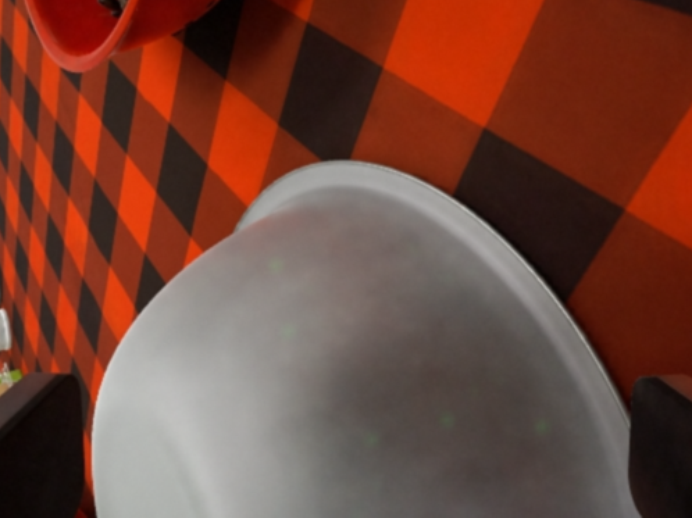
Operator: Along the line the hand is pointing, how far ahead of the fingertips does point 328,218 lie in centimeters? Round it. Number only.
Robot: 7
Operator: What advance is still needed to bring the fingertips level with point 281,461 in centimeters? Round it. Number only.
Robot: 2
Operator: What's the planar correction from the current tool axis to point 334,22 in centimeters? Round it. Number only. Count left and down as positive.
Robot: (+0, -8)
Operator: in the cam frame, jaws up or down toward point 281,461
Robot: down
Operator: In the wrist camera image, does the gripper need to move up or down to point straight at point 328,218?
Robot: up
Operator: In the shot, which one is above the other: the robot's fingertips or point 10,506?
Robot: the robot's fingertips
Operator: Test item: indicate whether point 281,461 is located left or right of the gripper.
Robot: left
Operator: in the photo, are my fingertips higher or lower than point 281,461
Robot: higher
